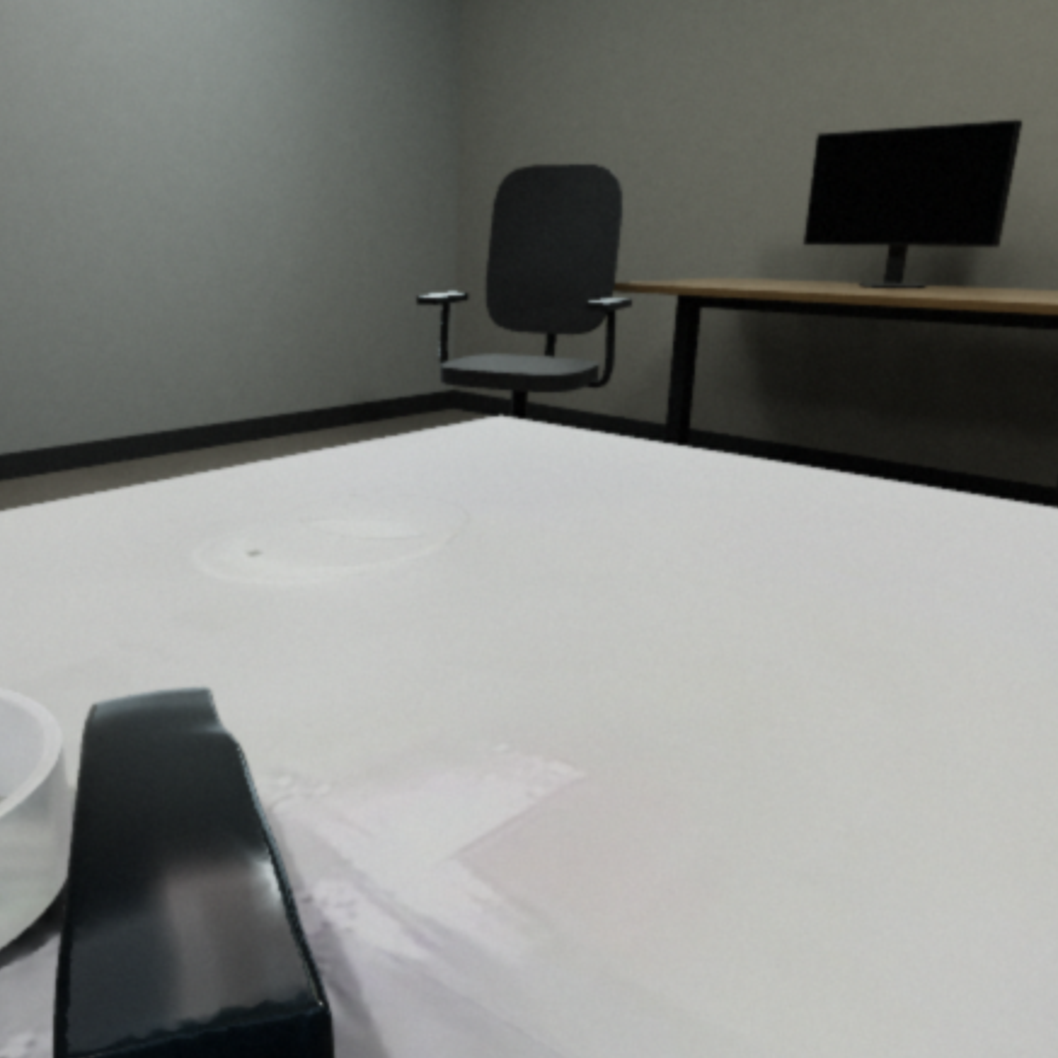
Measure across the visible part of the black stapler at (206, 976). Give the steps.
Actual span: about 3.5 cm
Opposite edges: (53, 999), (314, 961)
Span in pixels = sqrt((314 - 53)^2 + (999 - 961)^2) = 264 px
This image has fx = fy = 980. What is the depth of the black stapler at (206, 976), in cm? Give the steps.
Distance from the camera = focal length * actual span / span in pixels = 980 * 3.5 / 264 = 13.0 cm
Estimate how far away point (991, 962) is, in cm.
22.2
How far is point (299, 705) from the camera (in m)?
0.342
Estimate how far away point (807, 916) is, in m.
0.237
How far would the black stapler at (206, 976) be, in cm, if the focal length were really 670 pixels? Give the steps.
Distance from the camera = focal length * actual span / span in pixels = 670 * 3.5 / 264 = 8.9 cm
